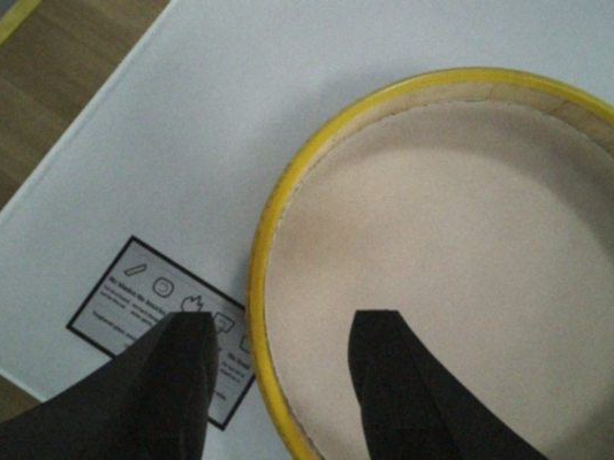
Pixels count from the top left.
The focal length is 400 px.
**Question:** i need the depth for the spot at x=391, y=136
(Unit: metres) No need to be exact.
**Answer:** Maybe 0.21 m.

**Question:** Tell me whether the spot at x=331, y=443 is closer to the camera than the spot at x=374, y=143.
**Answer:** yes

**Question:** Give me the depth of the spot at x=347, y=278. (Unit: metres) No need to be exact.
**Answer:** Its depth is about 0.20 m.

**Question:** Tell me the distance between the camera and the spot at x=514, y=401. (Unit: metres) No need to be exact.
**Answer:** Its depth is about 0.19 m.

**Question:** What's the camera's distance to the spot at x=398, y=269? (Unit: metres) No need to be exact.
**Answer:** About 0.20 m.

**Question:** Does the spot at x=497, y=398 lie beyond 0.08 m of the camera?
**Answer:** yes

